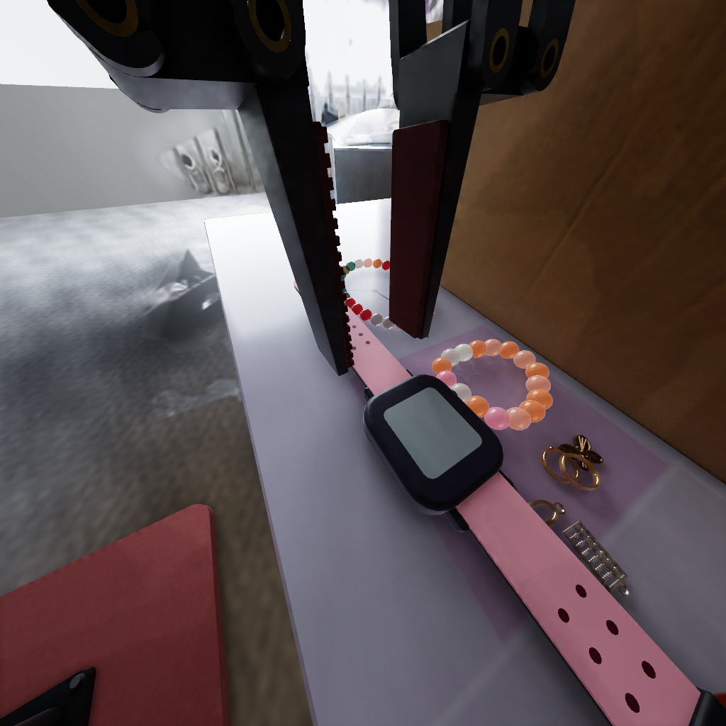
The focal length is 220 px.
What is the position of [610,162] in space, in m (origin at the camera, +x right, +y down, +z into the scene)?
(0.087, -0.070, 0.079)

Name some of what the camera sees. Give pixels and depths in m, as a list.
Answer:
- gold ring (593, 486): 0.079 m

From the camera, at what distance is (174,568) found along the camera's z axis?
35.0 cm

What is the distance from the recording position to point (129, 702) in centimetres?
27.2

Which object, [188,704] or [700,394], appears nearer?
[700,394]

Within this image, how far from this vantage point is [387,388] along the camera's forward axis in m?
0.096

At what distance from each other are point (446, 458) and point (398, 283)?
7.2cm

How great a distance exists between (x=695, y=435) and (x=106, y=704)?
610 millimetres

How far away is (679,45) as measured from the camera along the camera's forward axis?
6.1cm

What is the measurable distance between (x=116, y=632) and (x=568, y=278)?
2.058 feet

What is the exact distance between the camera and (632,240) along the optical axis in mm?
81

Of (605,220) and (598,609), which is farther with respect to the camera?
(605,220)

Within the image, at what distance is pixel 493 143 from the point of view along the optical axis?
0.350 feet

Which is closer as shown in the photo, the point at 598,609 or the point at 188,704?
the point at 598,609

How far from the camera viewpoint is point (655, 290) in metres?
0.081

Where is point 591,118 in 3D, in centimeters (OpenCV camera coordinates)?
(8.0, -8.6, 7.8)

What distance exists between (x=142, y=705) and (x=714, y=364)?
597 mm

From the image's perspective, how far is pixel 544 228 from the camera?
10.2 centimetres
